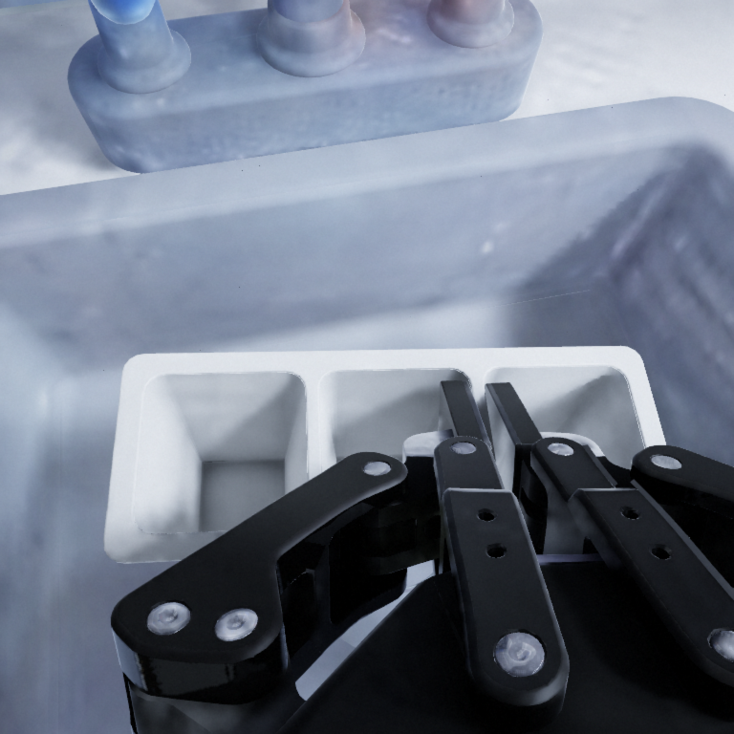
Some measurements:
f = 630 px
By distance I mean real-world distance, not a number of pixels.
- how far the spot at pixel 292,538 from the spot at pixel 224,394
- Around 7.8 centimeters
- depth of the spot at pixel 578,436
- Around 14.2 centimeters
- Depth check: is the spot at pixel 292,538 in front of the spot at pixel 676,463 from the camera's point of view?
- Yes
